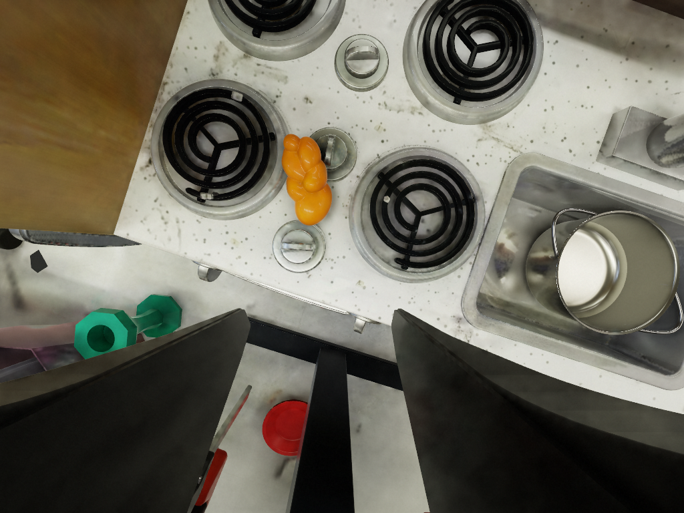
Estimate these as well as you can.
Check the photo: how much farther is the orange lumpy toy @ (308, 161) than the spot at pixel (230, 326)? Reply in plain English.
Just about 0.146 m.
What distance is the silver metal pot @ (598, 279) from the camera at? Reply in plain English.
Roughly 0.342 m from the viewpoint.
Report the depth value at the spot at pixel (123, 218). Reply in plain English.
I'd say 0.271 m.
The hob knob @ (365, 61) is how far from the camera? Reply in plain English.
It's roughly 0.257 m from the lens.
